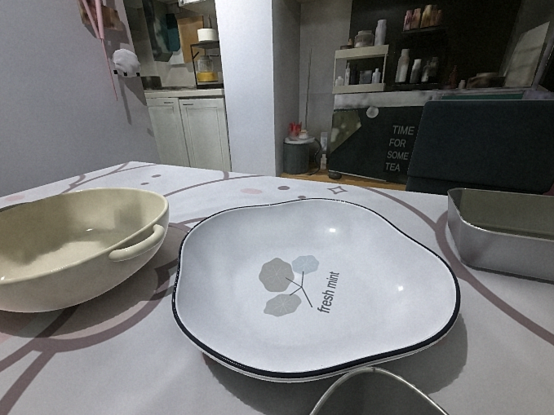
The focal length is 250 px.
* **the grey rectangular tray located at 547,220 range from camera (centimeters):** 26.7
* **the cream bowl located at 78,248 range from camera (centimeters):** 26.2
* **the white leaf print dish located at 336,262 range from camera (centimeters):** 23.4
* **the spot at pixel 454,193 range from camera (centimeters):** 28.9
* **the spot at pixel 480,232 range from camera (centimeters):** 20.9
* **the spot at pixel 290,365 range from camera (centimeters):** 13.2
* **d(the cream bowl located at 78,248, the grey rectangular tray located at 547,220) (centimeters):** 48.9
